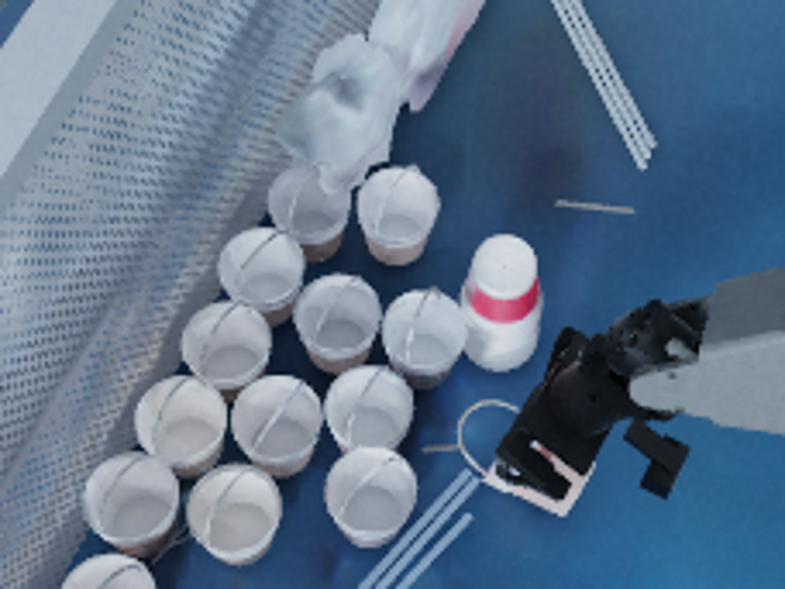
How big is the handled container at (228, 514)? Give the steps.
True size ≈ 8.0 cm
Edges: (203, 478), (271, 547)
Apparent size = √((271 - 203)² + (547 - 478)²) = 97 px
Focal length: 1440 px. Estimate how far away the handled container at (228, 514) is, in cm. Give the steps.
Depth = focal length × true size / apparent size = 1440 × 8.0 / 97 = 118.8 cm
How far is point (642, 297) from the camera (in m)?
1.377
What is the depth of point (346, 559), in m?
1.226
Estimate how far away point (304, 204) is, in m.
1.360
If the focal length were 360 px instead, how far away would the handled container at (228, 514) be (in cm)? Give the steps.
Depth = focal length × true size / apparent size = 360 × 8.0 / 97 = 29.7 cm
